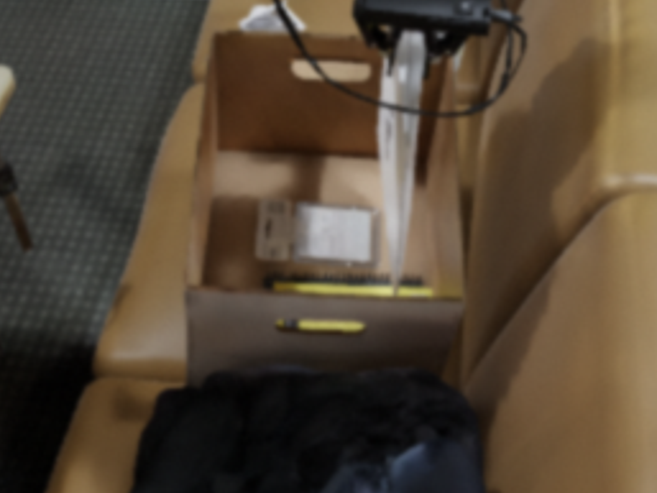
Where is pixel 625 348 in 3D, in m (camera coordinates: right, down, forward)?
(0.267, 0.091, 1.116)

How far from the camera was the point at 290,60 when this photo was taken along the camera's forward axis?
160.4cm

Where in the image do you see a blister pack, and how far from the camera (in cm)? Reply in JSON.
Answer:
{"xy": [351, 223], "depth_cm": 169.5}

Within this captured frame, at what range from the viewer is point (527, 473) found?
1.187 m

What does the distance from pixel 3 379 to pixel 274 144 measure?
758 millimetres

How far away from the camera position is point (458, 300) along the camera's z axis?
53.85 inches

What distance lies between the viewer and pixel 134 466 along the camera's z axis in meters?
1.506

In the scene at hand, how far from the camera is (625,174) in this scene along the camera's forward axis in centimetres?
124.1

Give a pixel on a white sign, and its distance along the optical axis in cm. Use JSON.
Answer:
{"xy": [402, 164], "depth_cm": 127.8}

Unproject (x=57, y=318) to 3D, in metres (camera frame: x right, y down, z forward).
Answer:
(-0.498, 0.130, 2.272)

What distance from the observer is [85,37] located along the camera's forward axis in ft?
9.202

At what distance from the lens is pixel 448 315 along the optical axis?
1.389 meters

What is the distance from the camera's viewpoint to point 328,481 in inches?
51.33

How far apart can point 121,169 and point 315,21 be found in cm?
66.5
